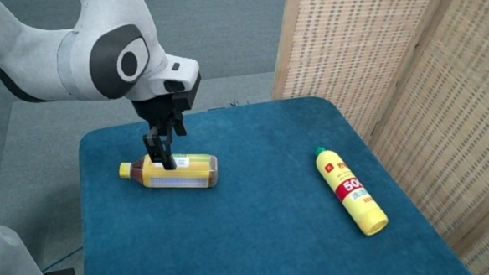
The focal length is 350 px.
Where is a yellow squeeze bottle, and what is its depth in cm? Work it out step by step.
Pixel: (329, 162)
Edges: (321, 152), (379, 230)
Apparent size = √((379 − 321)² + (230 − 152)²) = 97 px
Real size ≈ 20.8 cm
Depth = focal length × real size ÷ apparent size = 350 × 20.8 ÷ 97 = 75.1 cm
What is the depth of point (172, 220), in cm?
71.3
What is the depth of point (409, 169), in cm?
123.7
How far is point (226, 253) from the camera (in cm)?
67.5
